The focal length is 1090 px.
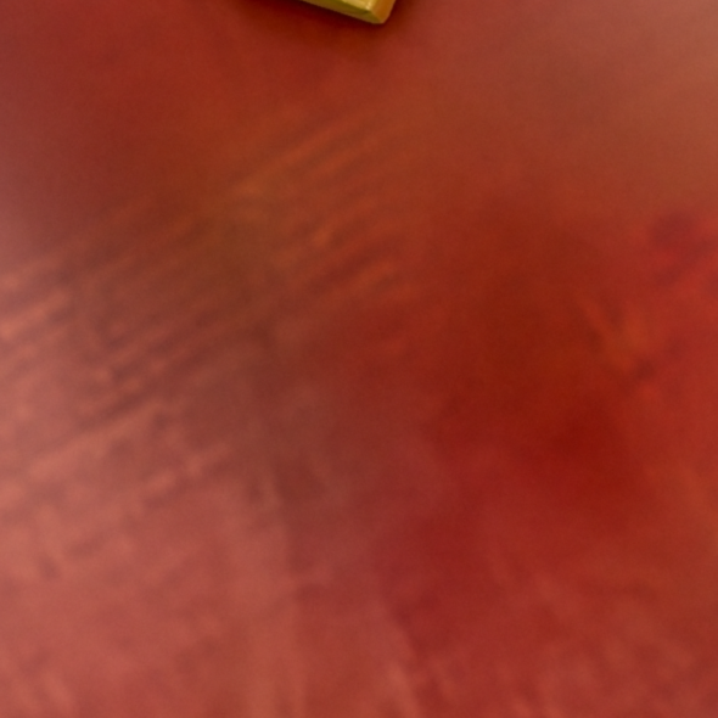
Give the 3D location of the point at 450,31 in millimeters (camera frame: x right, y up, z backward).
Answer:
(9, 34, -110)

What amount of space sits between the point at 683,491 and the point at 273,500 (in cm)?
4.1

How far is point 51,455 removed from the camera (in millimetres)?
114

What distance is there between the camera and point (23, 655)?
114mm

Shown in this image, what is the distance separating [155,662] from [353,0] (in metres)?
0.068

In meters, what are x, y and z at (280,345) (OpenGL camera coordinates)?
(-0.008, 0.002, -0.112)

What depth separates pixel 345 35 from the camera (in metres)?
0.111

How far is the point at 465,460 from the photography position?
0.109 metres

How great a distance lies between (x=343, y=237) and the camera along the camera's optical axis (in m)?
0.111

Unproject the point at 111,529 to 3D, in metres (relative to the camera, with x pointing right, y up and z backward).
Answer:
(-0.025, -0.017, -0.113)

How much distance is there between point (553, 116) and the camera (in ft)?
0.357

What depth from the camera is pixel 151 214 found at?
113 millimetres

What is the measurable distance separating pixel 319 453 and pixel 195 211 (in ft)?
0.091

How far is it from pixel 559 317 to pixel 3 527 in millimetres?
60

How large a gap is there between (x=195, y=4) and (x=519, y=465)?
0.189 feet

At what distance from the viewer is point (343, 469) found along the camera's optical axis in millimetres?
111

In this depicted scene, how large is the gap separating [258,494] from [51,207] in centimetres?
3.6

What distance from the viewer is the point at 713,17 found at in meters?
0.107
